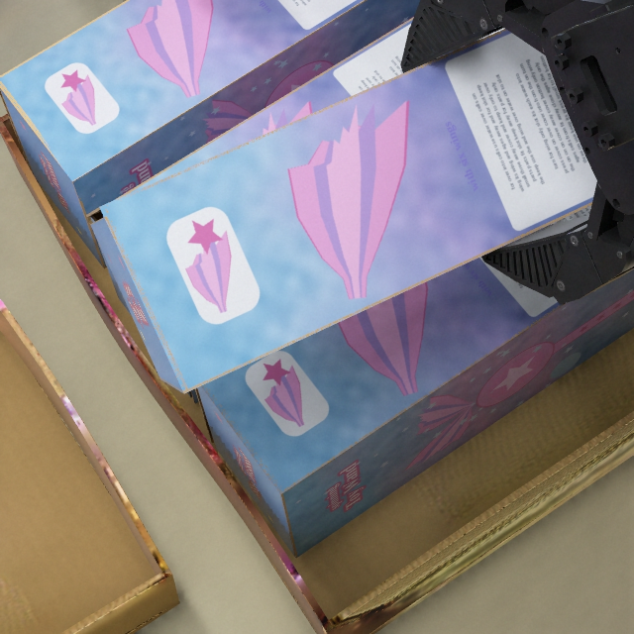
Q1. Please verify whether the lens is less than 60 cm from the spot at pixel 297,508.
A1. No.

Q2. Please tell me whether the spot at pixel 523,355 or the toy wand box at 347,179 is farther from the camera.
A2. The spot at pixel 523,355.

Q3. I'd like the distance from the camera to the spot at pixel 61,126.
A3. About 94.6 cm.

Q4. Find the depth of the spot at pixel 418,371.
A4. About 86.7 cm.

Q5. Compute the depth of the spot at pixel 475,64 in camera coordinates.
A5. About 73.0 cm.

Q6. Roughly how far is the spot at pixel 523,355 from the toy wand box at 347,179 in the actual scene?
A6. About 21.8 cm.

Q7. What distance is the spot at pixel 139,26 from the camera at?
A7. About 97.3 cm.

